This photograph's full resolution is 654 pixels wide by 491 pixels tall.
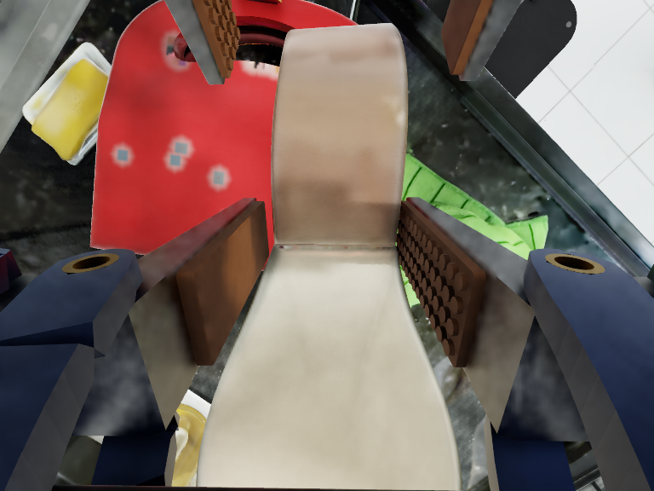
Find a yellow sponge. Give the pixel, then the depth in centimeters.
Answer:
[79, 104], 26.1 centimeters

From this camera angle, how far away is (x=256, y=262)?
0.085m

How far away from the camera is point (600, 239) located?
0.934 ft

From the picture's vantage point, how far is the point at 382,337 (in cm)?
10.6

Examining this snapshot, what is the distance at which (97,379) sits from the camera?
0.039 metres

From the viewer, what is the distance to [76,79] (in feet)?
0.843

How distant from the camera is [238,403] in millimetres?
111

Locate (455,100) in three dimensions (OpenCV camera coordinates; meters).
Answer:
(0.119, -0.134, 0.262)

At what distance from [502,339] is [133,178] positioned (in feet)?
0.777

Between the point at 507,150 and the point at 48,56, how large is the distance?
438 mm

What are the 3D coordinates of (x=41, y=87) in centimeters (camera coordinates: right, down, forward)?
(-26.6, -14.7, 26.4)

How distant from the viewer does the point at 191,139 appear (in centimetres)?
19.7

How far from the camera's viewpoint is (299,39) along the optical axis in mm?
84

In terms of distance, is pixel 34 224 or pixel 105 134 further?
pixel 34 224

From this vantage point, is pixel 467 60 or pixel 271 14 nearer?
pixel 467 60

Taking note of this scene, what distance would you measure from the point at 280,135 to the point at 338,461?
128mm

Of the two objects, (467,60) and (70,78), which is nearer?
(467,60)

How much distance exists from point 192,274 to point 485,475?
46.4 centimetres
